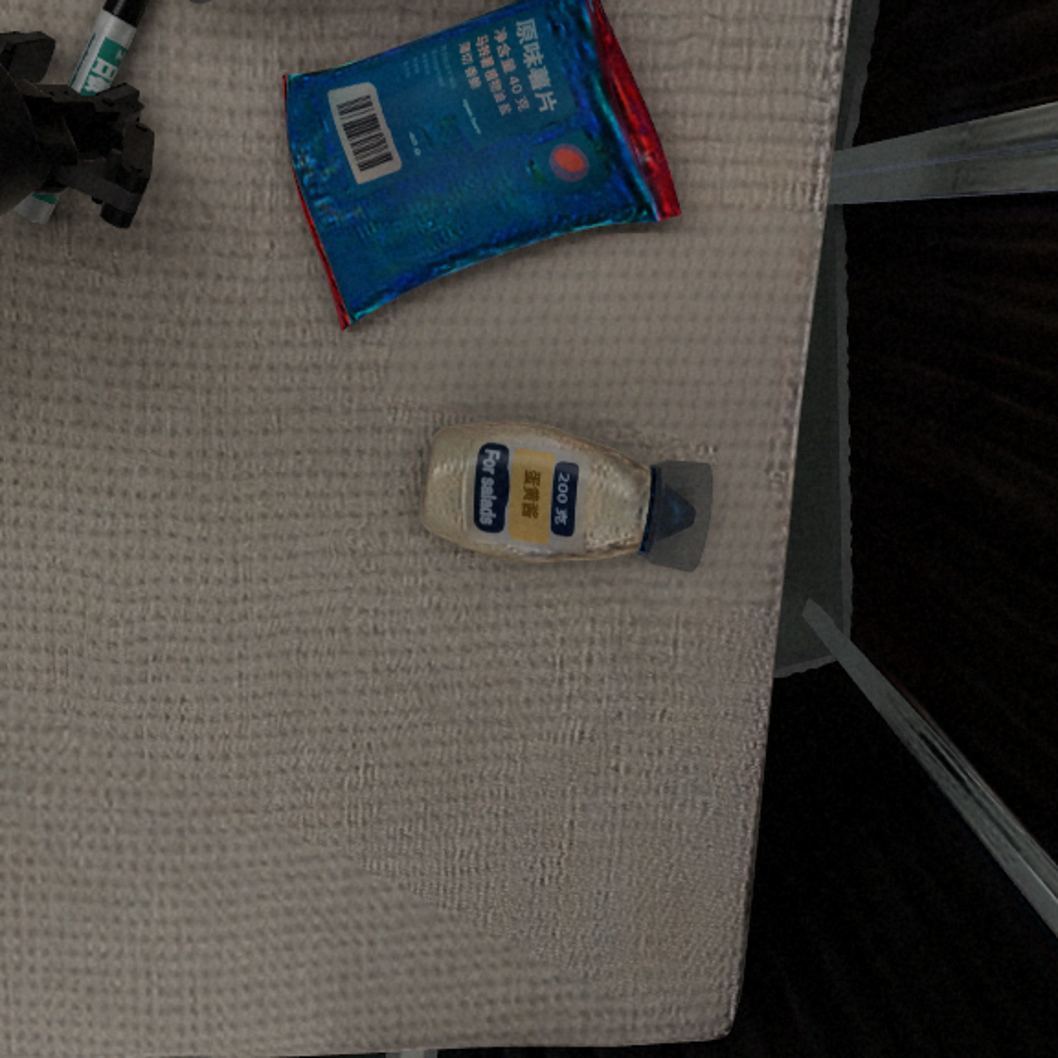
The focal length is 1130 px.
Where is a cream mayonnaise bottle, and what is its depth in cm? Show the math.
Position in the image: (561, 502)
Opposite edges: (424, 477), (653, 510)
Apparent size = sqrt((653 - 424)^2 + (510 - 477)^2) = 231 px
Actual size: about 11.6 cm
Distance = focal length * actual size / apparent size = 1130 * 11.6 / 231 = 56.7 cm
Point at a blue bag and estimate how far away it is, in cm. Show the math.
Position in the image: (449, 168)
Opposite edges: (301, 206), (642, 95)
Apparent size = sqrt((642 - 301)^2 + (206 - 95)^2) = 359 px
Actual size: about 17.1 cm
Distance = focal length * actual size / apparent size = 1130 * 17.1 / 359 = 53.8 cm
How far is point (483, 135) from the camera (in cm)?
53.0
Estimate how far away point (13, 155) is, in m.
0.404
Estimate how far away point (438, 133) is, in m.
0.527
